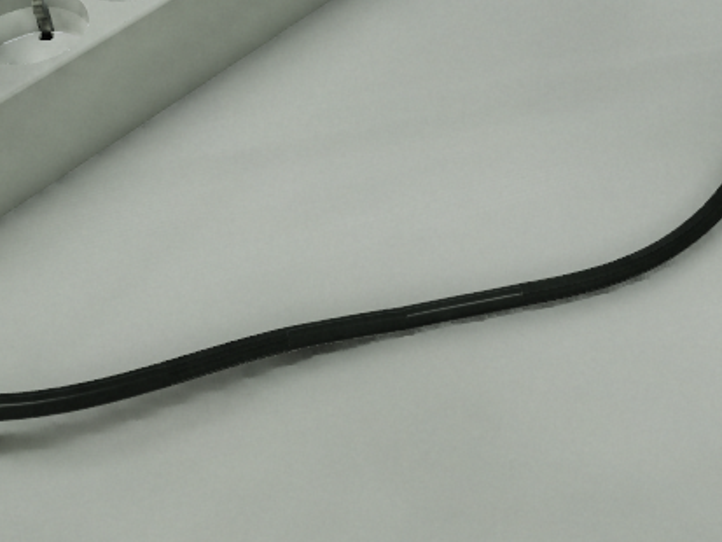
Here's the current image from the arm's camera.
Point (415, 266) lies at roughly 31.9 centimeters from the camera.
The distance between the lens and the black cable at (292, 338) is 28.4 centimeters.
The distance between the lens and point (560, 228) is 33.0 centimeters.
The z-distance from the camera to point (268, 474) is 27.0 centimeters.
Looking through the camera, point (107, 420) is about 28.0 centimeters away.
